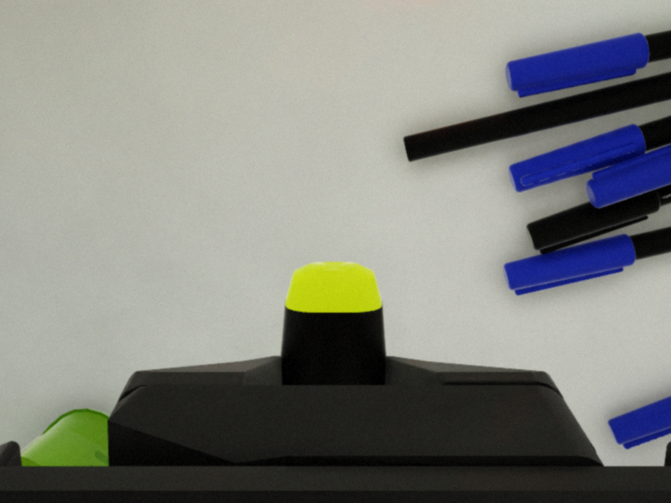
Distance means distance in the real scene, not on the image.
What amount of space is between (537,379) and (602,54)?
0.583 ft

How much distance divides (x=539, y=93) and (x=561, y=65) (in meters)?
0.012

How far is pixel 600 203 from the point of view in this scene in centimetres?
28.8

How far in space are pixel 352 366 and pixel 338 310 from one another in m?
0.014

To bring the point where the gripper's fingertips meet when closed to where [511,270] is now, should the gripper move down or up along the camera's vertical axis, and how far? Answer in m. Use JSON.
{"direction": "up", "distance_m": 0.026}

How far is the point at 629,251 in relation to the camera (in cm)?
30.1

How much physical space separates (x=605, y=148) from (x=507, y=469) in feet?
0.665

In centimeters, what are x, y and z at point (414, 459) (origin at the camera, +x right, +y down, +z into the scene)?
(1.0, 2.7, 11.0)

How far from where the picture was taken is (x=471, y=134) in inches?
11.36

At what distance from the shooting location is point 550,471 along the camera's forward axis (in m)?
0.109

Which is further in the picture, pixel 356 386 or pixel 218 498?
pixel 356 386

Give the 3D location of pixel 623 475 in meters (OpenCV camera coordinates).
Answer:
(0.037, 0.029, 0.109)

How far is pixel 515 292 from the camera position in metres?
0.309

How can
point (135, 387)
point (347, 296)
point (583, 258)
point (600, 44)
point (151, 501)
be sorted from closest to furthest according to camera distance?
point (151, 501)
point (135, 387)
point (347, 296)
point (600, 44)
point (583, 258)

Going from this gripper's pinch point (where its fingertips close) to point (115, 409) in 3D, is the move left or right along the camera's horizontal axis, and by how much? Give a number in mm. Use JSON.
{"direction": "left", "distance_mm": 33}

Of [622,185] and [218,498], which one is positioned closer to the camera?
[218,498]

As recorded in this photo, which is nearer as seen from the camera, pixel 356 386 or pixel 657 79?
pixel 356 386

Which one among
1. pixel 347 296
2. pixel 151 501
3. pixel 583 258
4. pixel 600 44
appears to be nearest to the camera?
pixel 151 501

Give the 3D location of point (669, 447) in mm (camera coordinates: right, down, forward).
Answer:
(46, 27, 117)

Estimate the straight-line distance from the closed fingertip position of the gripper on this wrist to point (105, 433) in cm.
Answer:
13.8

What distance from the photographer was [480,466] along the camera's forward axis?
0.110 m

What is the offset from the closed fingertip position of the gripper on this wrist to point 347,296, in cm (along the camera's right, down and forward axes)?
(0.3, -2.2, -2.0)

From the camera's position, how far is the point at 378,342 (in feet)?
0.642

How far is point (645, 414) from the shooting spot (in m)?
0.326

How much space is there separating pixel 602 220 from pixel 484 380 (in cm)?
18.2

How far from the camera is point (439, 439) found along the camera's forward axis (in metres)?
0.118

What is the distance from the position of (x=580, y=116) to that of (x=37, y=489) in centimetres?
23.2
